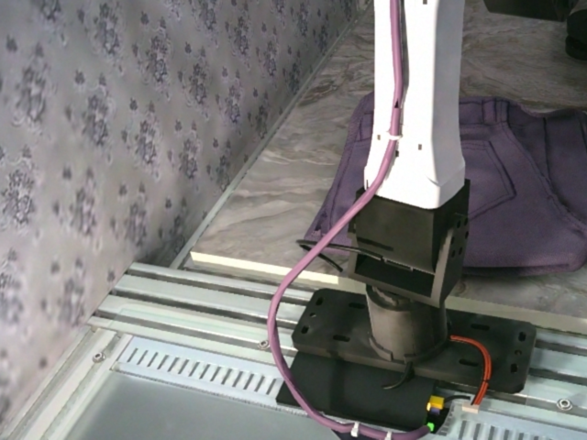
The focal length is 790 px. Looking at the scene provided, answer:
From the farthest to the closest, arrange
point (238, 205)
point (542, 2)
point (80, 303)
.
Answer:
point (238, 205)
point (80, 303)
point (542, 2)

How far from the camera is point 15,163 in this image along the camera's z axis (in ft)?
2.18

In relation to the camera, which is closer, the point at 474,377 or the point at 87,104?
the point at 474,377

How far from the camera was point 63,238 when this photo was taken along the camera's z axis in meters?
0.73

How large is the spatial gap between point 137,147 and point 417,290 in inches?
14.02

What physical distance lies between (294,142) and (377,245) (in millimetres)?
371

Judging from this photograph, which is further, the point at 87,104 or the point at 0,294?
the point at 87,104

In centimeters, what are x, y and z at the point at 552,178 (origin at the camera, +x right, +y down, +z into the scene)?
(26.0, -4.2, 78.9)

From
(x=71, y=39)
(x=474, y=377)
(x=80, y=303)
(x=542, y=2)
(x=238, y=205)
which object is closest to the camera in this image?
(x=474, y=377)

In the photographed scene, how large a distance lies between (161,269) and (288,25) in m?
0.45

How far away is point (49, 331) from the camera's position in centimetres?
72.8

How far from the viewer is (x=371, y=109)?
905 mm

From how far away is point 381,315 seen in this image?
24.57 inches

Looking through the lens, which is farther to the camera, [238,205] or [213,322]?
[238,205]

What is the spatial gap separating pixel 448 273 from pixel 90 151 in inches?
14.21

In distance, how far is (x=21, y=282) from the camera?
688mm

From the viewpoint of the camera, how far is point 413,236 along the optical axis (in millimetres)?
579

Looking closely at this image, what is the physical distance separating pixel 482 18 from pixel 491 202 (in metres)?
0.44

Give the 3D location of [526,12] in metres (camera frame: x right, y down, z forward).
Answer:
(0.205, -0.183, 0.691)

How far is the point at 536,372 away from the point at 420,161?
22.0 centimetres

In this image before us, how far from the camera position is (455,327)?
66.4 cm

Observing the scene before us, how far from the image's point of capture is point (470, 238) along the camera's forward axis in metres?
0.73

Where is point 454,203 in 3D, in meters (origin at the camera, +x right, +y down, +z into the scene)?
(0.120, -0.012, 0.588)
